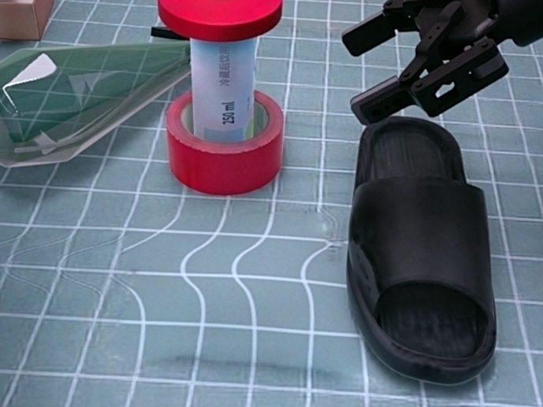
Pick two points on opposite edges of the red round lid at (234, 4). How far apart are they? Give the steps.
Physical size ≈ 9.4 cm
Opposite edges: (157, 4), (282, 4)
Size in the image = 282 - 157 = 125 px
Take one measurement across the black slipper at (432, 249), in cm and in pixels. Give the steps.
Physical size ≈ 10.4 cm
Opposite edges: (346, 257), (490, 244)
Size in the image = √((490 - 346)² + (257 - 244)²) = 145 px
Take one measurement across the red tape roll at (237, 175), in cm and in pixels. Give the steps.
Physical size ≈ 9.8 cm
Opposite edges: (167, 143), (282, 142)
Size in the image = √((282 - 167)² + (143 - 142)²) = 115 px
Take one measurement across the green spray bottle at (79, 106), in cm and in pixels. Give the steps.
Physical size ≈ 9.0 cm
Opposite edges: (77, 45), (82, 150)
Size in the image = √((82 - 77)² + (150 - 45)²) = 105 px
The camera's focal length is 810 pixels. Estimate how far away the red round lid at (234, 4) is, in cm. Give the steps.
Distance from the camera = focal length · physical size / size in the image = 810 · 9.4 / 125 = 60.9 cm
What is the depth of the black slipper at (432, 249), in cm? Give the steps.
Distance from the camera = focal length · physical size / size in the image = 810 · 10.4 / 145 = 58.1 cm
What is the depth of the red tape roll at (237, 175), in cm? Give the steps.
Distance from the camera = focal length · physical size / size in the image = 810 · 9.8 / 115 = 69.0 cm
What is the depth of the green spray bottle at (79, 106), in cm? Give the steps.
Distance from the camera = focal length · physical size / size in the image = 810 · 9.0 / 105 = 69.4 cm
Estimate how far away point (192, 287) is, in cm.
61.2
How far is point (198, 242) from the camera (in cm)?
64.9
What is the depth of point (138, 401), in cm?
53.3
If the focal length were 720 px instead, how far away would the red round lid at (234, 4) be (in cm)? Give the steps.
Distance from the camera = focal length · physical size / size in the image = 720 · 9.4 / 125 = 54.1 cm
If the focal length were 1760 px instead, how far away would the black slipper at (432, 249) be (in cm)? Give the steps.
Distance from the camera = focal length · physical size / size in the image = 1760 · 10.4 / 145 = 126.2 cm
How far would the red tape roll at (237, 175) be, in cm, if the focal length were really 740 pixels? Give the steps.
Distance from the camera = focal length · physical size / size in the image = 740 · 9.8 / 115 = 63.1 cm
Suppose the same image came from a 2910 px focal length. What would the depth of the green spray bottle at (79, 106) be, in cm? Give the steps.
Distance from the camera = focal length · physical size / size in the image = 2910 · 9.0 / 105 = 249.4 cm
